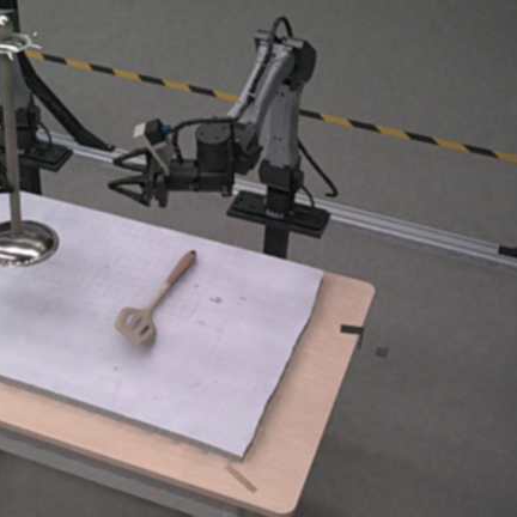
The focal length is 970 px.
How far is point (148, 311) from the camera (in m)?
1.84
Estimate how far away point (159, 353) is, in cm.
176.8
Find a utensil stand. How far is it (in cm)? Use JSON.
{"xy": [14, 250], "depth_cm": 174.4}
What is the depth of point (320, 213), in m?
2.08
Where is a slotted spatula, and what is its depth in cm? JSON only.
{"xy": [133, 336], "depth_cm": 174.9}
